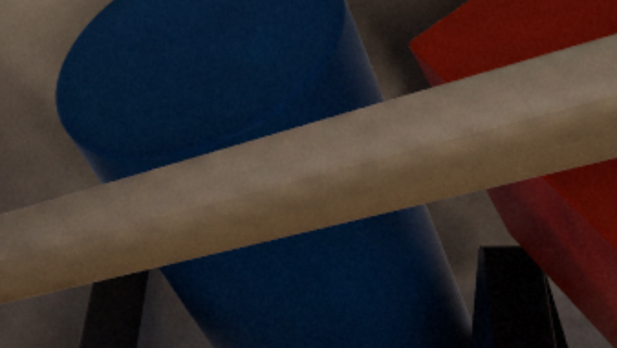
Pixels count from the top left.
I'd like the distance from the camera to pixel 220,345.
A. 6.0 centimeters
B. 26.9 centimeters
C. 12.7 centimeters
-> C
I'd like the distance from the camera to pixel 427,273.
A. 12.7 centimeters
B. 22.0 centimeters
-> A
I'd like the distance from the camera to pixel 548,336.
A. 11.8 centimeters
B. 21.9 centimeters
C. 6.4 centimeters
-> A
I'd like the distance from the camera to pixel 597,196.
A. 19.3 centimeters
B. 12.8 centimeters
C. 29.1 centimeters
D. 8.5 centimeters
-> D
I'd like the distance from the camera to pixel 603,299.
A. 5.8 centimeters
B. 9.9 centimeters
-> B
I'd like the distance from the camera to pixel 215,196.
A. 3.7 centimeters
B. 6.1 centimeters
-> B
